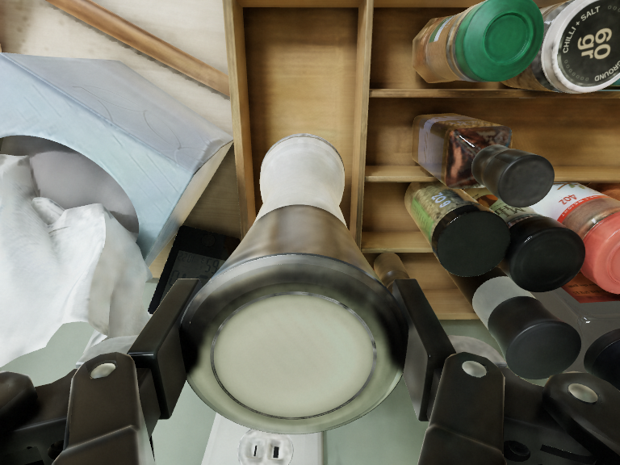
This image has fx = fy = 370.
1. Depth check: which is nearer the camera, the brown wooden spoon near (118, 31) or the spice bottle near (438, 36)?
[a] the spice bottle
[b] the brown wooden spoon
[a] the spice bottle
2. From where the camera stands, is the point at (38, 160) or the point at (490, 261) closer?
[a] the point at (490, 261)
[b] the point at (38, 160)
[b] the point at (38, 160)
3. checking depth order, the small dark bottle near (462, 152) or the point at (408, 257) nearer the camera?
[a] the small dark bottle near (462, 152)
[b] the point at (408, 257)
[a] the small dark bottle near (462, 152)
